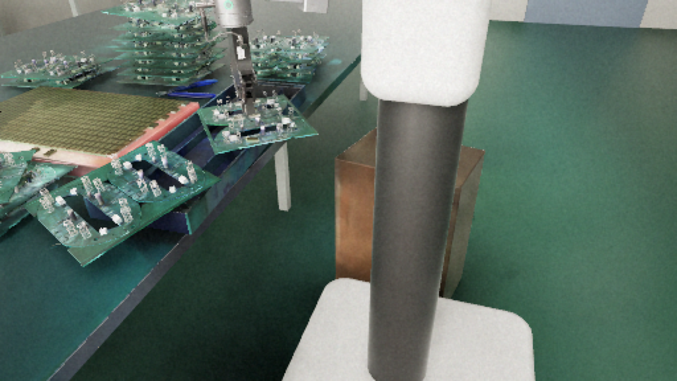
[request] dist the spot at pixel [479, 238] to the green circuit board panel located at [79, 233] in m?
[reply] 1.50
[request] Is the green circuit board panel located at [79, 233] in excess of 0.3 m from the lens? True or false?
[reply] True
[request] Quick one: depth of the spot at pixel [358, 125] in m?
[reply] 2.67
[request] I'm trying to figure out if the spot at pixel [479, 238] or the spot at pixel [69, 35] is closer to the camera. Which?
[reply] spot at pixel [69, 35]
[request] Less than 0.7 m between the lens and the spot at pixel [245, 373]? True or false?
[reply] False
